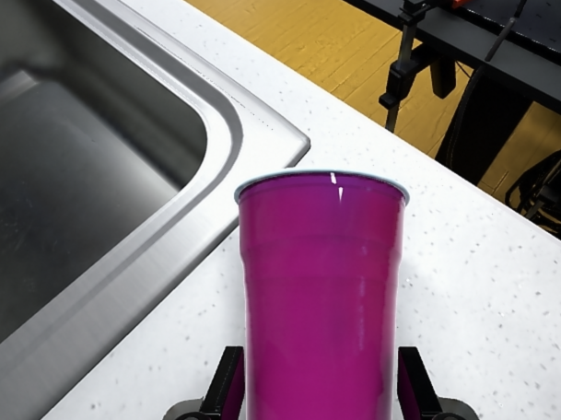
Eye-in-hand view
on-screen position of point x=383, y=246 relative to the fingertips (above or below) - above
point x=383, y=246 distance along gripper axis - 13 millimetres
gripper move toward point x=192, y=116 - left: 103 millimetres, up: 96 millimetres and forward: 169 millimetres
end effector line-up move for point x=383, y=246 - right: 27 millimetres and up: 44 millimetres
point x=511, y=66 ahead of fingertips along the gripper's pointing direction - 241 millimetres
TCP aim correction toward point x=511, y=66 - right: 182 millimetres and up: 142 millimetres
